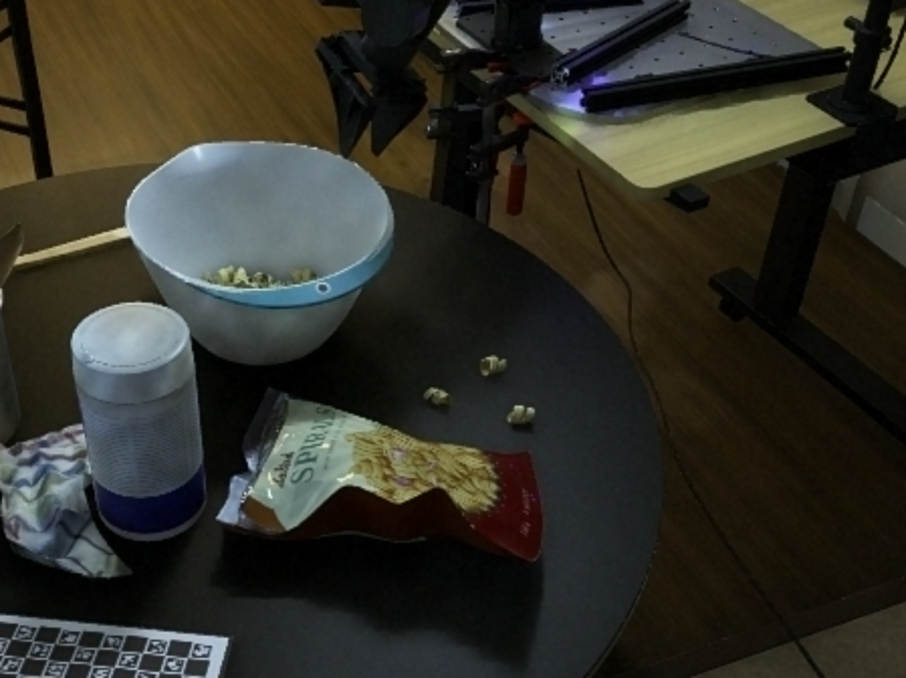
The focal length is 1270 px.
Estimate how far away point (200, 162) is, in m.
1.479
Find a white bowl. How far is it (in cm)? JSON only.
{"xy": [176, 214], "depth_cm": 146.5}
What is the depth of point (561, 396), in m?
1.370
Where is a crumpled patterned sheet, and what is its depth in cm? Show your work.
Position in the image: (55, 519)
Edge pixels: (4, 529), (86, 500)
Apparent size = √((86 − 4)² + (529 − 500)²) = 87 px
Real size ≈ 8.5 cm
Depth = focal length × real size / apparent size = 1270 × 8.5 / 87 = 124.1 cm
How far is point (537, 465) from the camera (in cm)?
129.1
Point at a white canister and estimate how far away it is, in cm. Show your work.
Position in the image: (144, 471)
Edge pixels: (89, 463), (201, 450)
Apparent size = √((201 − 89)² + (463 − 450)²) = 113 px
Real size ≈ 10.5 cm
Depth = focal length × real size / apparent size = 1270 × 10.5 / 113 = 118.0 cm
